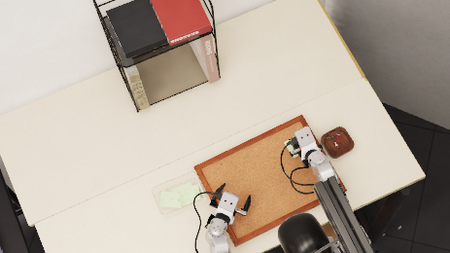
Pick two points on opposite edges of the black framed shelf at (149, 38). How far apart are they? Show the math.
Actual size ≈ 34.5 cm
Opposite edges: (111, 53), (213, 13)
Size in pixels = √((213 - 111)² + (53 - 13)²) = 110 px
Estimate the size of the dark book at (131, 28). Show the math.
Actual size ≈ 13.5 cm
Opposite edges: (115, 35), (157, 18)
Size in pixels = √((157 - 115)² + (35 - 18)²) = 45 px
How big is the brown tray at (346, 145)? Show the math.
Actual size ≈ 9.3 cm
Opposite edges: (325, 149), (349, 135)
Size in pixels = √((349 - 325)² + (149 - 135)²) = 28 px
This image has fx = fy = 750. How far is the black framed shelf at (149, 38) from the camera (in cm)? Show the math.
Depth = focal length × actual size / size in pixels = 750 × 34.5 / 110 = 235.2 cm
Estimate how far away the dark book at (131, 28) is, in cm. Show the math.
Depth = focal length × actual size / size in pixels = 750 × 13.5 / 45 = 225.0 cm
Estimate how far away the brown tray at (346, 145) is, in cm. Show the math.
Depth = focal length × actual size / size in pixels = 750 × 9.3 / 28 = 249.1 cm
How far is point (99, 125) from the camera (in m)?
2.50
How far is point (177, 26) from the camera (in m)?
2.22
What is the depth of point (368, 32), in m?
2.90
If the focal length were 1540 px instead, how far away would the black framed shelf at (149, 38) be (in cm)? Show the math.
Depth = focal length × actual size / size in pixels = 1540 × 34.5 / 110 = 483.0 cm
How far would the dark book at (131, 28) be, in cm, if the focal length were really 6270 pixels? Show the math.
Depth = focal length × actual size / size in pixels = 6270 × 13.5 / 45 = 1881.0 cm
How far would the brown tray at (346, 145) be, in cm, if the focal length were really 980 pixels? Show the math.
Depth = focal length × actual size / size in pixels = 980 × 9.3 / 28 = 325.5 cm
